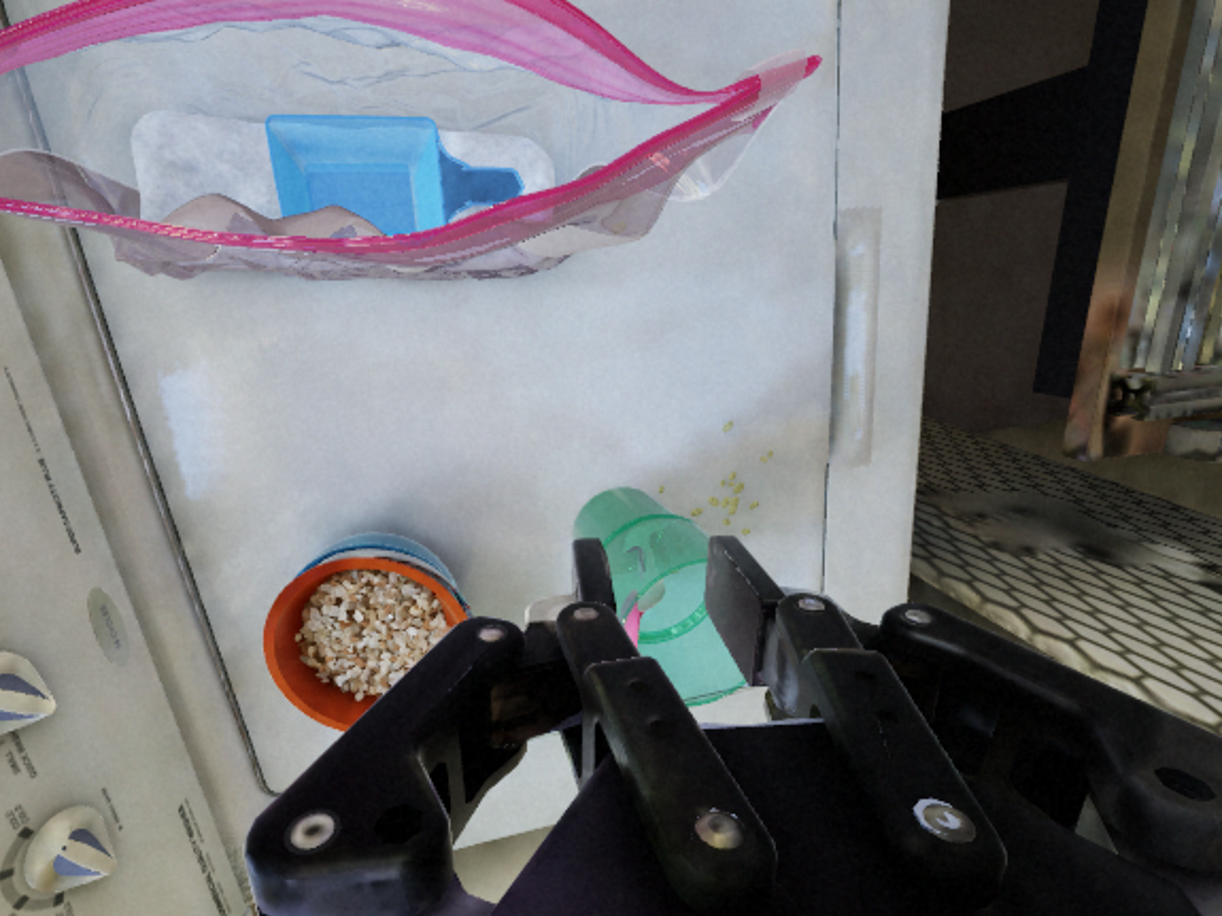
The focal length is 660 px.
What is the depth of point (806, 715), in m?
0.107
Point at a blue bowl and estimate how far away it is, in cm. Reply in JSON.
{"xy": [392, 545], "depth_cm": 38.1}
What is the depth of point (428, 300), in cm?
38.0
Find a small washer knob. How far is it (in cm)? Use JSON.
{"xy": [96, 853], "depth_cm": 33.7}
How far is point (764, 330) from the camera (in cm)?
43.4
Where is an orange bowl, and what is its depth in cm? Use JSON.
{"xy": [296, 685], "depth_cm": 37.1}
